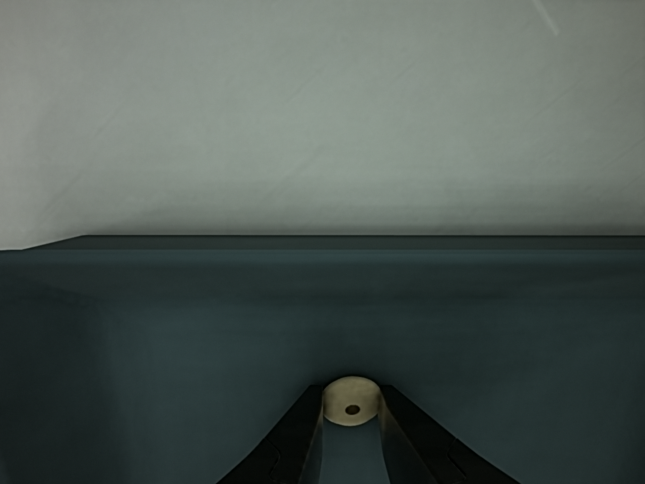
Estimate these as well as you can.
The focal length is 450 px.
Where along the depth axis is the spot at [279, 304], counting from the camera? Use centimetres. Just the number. 12.5
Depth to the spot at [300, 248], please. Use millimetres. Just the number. 105
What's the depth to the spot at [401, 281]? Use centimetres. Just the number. 11.0
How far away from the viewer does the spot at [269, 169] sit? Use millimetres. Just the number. 124
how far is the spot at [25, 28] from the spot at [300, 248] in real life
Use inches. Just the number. 3.4
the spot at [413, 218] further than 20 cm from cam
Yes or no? no
